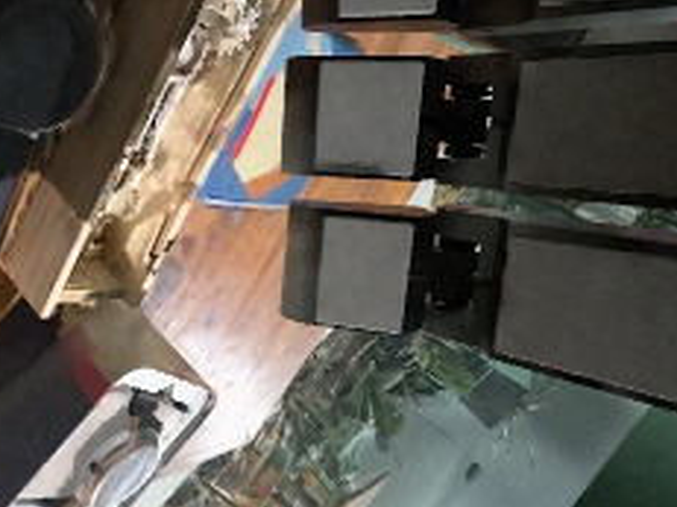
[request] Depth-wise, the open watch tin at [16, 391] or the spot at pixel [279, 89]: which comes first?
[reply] The open watch tin at [16, 391].
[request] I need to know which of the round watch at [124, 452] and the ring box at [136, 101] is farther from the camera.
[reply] It would be the round watch.
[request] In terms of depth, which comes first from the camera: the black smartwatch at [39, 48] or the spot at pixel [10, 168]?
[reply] The black smartwatch at [39, 48], it seems.
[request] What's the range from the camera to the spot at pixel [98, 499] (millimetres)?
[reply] Maybe 217 mm.
